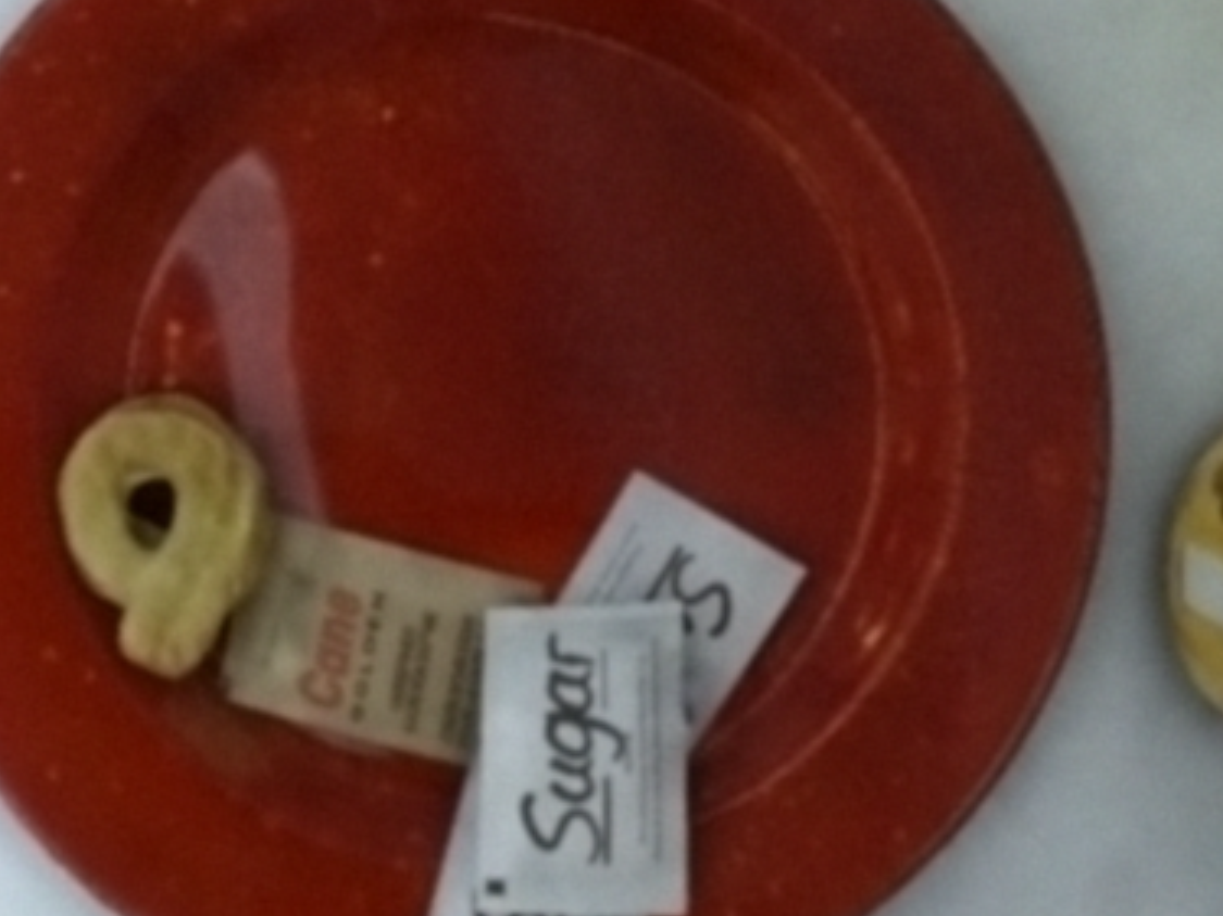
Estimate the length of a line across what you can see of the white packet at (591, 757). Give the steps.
Real span ≈ 3.9 cm
Edge pixels: (482, 757), (684, 757)
Span in the image = 684 - 482 = 202 px
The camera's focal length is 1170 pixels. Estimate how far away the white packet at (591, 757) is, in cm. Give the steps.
Depth = focal length × real span / span in the image = 1170 × 3.9 / 202 = 22.6 cm
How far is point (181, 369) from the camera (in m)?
0.240
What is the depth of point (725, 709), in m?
0.233
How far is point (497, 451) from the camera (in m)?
0.239
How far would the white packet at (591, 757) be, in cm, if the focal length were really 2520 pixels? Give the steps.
Depth = focal length × real span / span in the image = 2520 × 3.9 / 202 = 48.7 cm
